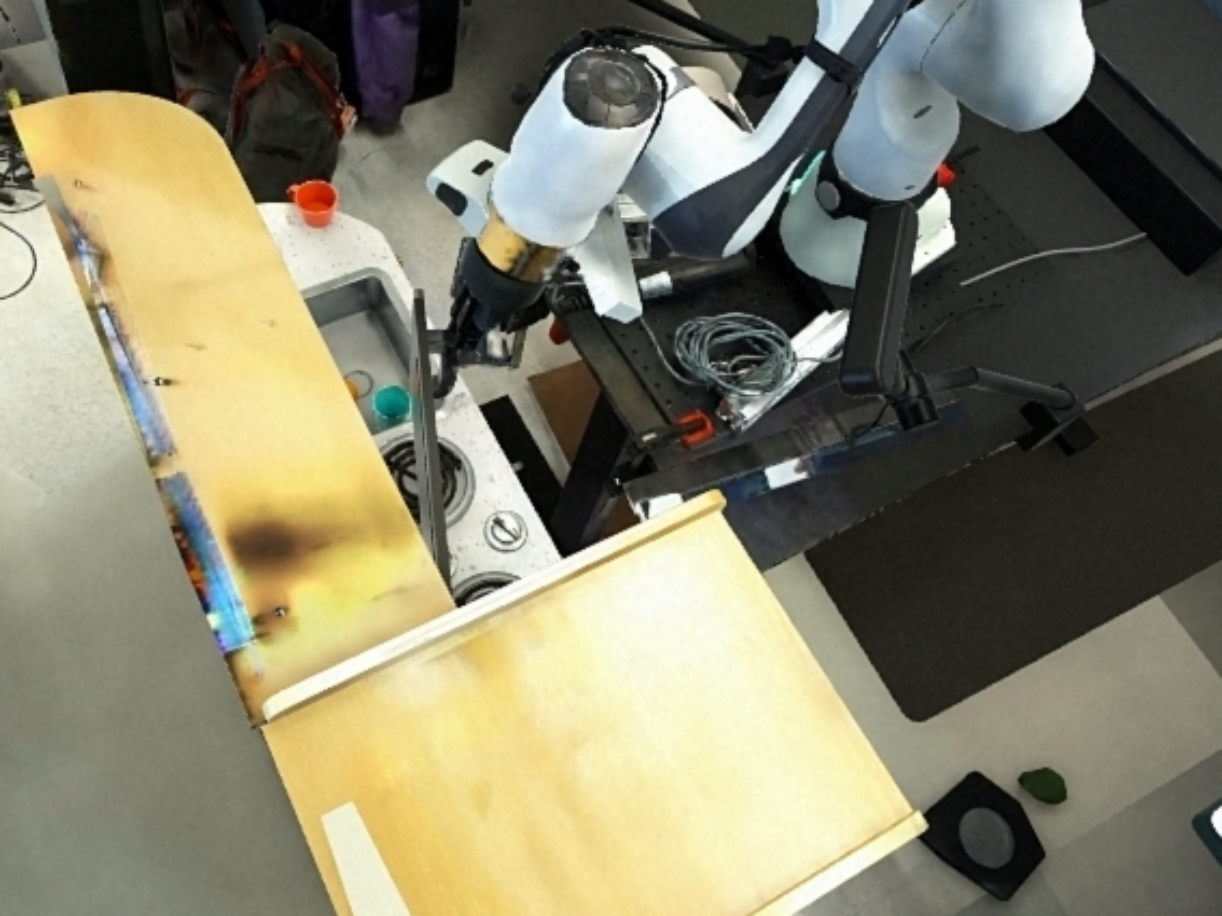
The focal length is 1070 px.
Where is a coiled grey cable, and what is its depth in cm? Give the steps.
Position in the image: (757, 335)
Endpoints: (689, 321), (786, 383)
Apparent size = √((786 − 689)² + (383 − 321)²) = 115 px
True size ≈ 14.2 cm
Distance from the camera = focal length × true size ÷ apparent size = 1070 × 14.2 ÷ 115 = 132.1 cm
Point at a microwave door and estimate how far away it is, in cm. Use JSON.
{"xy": [434, 522], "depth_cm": 86.2}
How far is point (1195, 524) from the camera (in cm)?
205.4
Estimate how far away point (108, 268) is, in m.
0.928
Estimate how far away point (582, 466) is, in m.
1.628
